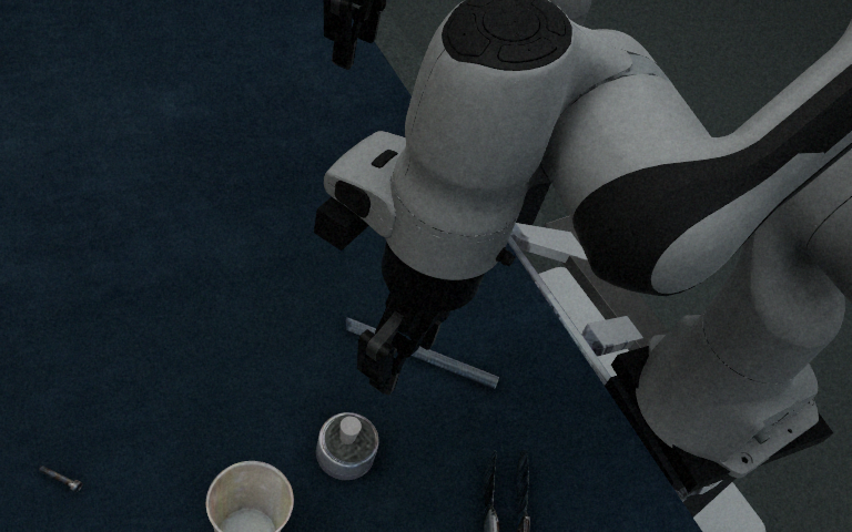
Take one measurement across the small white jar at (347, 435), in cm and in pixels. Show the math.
Physical size ≈ 6.4 cm
Opposite edges: (347, 412), (347, 475)
Apparent size = 475 − 412 = 63 px
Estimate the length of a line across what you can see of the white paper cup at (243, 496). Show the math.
Physical size ≈ 7.5 cm
Opposite edges: (206, 496), (293, 496)
Apparent size = 293 − 206 = 87 px
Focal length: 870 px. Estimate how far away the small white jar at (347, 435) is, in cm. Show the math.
Depth = focal length × physical size ÷ apparent size = 870 × 6.4 ÷ 63 = 88.4 cm
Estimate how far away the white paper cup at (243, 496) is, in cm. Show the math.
Depth = focal length × physical size ÷ apparent size = 870 × 7.5 ÷ 87 = 75.0 cm
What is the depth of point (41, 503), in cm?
80.1
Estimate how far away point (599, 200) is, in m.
0.491
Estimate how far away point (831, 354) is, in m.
2.119
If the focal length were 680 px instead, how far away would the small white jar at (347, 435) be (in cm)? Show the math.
Depth = focal length × physical size ÷ apparent size = 680 × 6.4 ÷ 63 = 69.1 cm
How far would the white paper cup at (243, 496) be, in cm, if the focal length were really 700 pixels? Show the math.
Depth = focal length × physical size ÷ apparent size = 700 × 7.5 ÷ 87 = 60.3 cm
